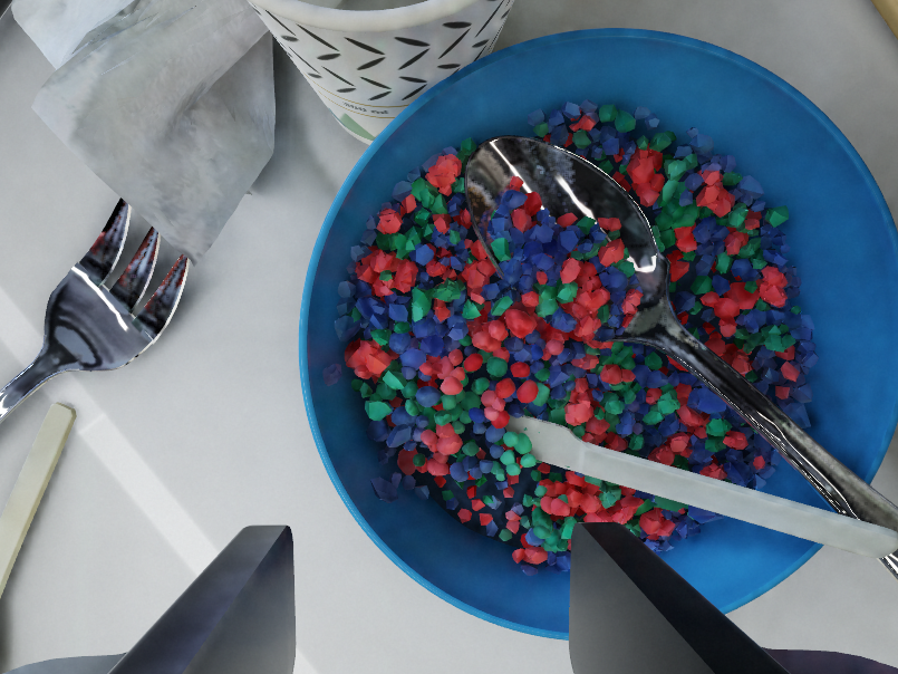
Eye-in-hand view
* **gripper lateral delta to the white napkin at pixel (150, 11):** left: 3.2in
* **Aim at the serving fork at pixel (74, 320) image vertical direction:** up
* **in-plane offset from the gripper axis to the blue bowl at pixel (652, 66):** right: 2.5in; up: 4.4in
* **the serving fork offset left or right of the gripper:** left: 5.5in
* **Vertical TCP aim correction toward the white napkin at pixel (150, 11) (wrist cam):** up
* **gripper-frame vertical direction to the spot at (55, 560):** down
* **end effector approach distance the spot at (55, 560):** 6.0in
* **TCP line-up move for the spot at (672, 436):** right: 3.3in; up: 0.1in
